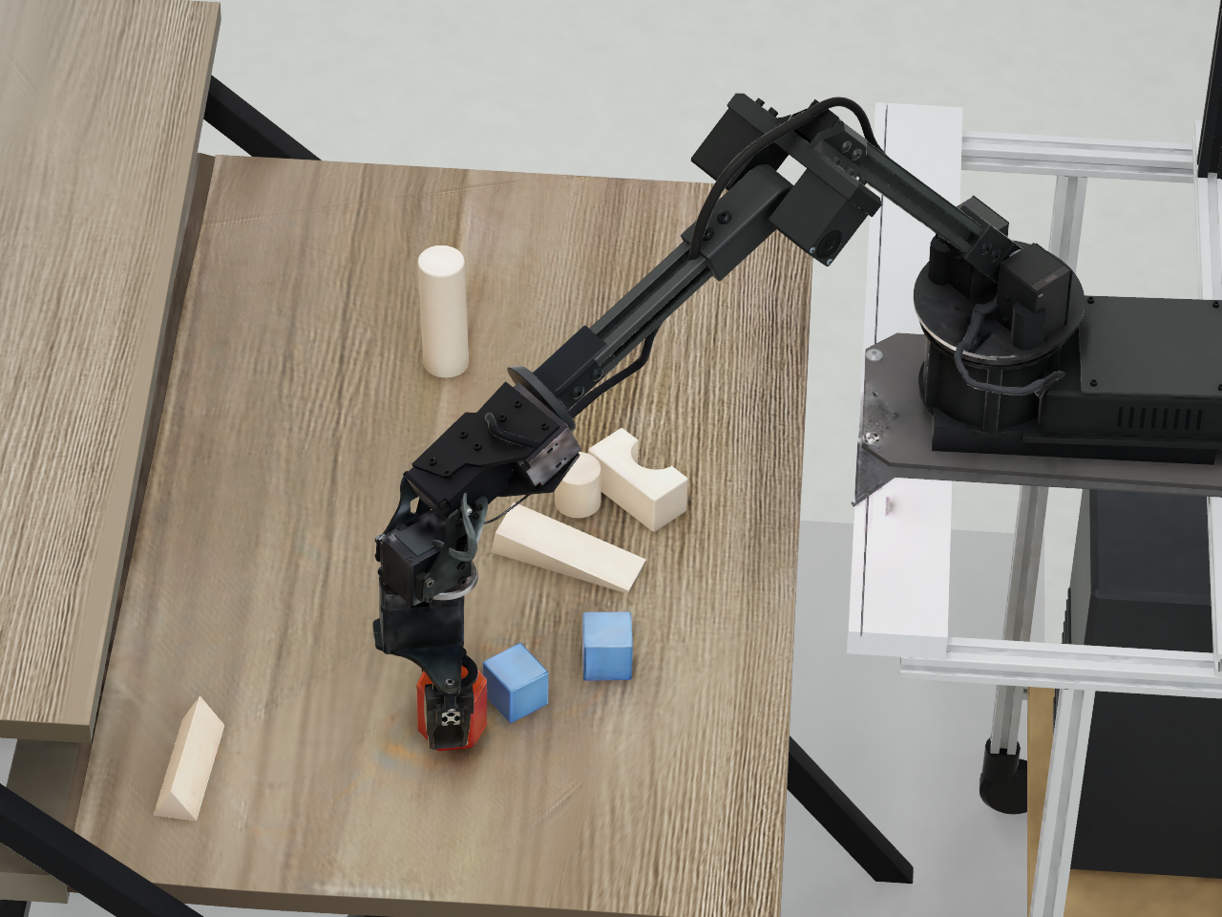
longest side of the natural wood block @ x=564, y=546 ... 9 cm
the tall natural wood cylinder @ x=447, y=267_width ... 3 cm
